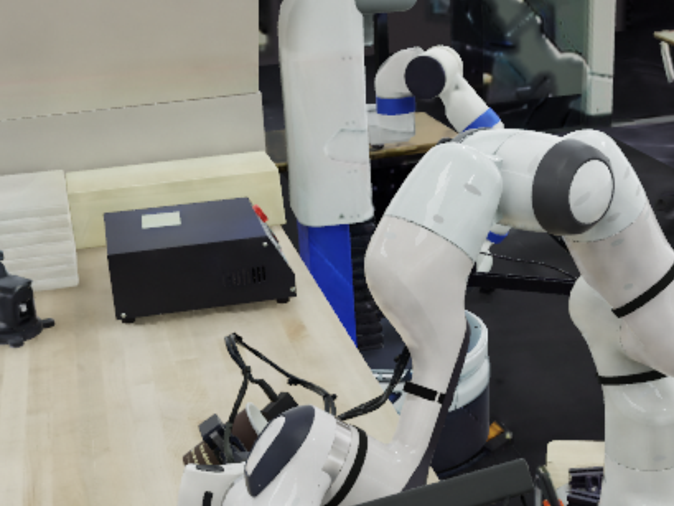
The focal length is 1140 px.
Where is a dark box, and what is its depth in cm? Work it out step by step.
Location: (155, 248)
Edges: (109, 269), (281, 246)
Apparent span = √((281 − 109)² + (269 − 246)²) = 174 px
Real span ≈ 33.3 cm
Distance from the camera = focal length × real span / apparent span = 1140 × 33.3 / 174 = 218.2 cm
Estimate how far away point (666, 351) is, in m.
1.404
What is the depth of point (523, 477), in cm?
96.8
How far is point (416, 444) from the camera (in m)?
1.199
